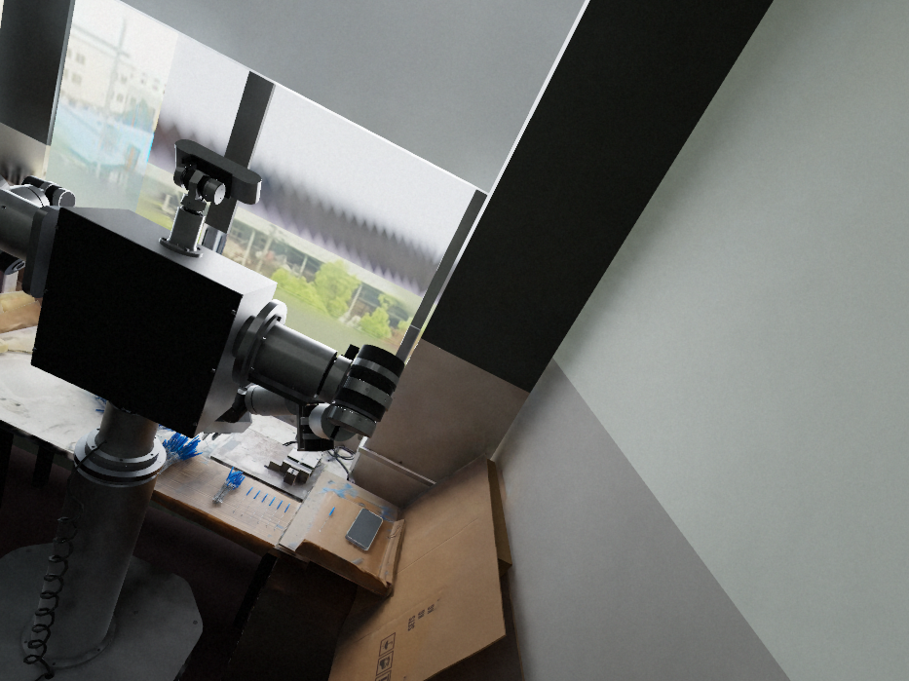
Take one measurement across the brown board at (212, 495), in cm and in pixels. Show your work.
True span ~ 37.4 cm
Edge pixels: (162, 470), (284, 531)
Apparent span = sqrt((284 - 162)**2 + (531 - 470)**2) = 136 px
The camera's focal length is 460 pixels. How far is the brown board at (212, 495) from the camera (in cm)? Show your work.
Depth = focal length * true span / apparent span = 460 * 37.4 / 136 = 126.5 cm
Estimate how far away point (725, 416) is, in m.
0.669
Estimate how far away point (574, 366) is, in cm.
128.4
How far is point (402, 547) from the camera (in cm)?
140.6
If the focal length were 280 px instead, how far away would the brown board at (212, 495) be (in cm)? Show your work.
Depth = focal length * true span / apparent span = 280 * 37.4 / 136 = 77.0 cm
